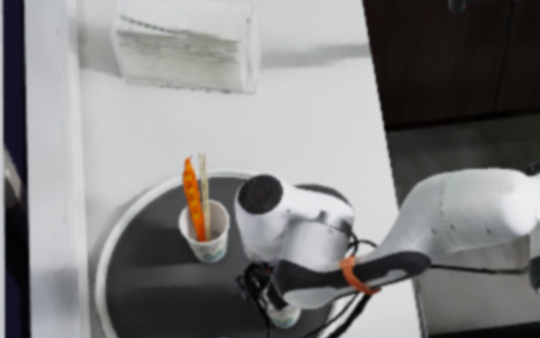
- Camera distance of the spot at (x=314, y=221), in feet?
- about 6.2 feet
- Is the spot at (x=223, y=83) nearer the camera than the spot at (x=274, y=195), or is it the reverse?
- the spot at (x=274, y=195)
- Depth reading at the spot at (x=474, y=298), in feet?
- about 10.6 feet
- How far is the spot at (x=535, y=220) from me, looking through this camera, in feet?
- about 5.6 feet
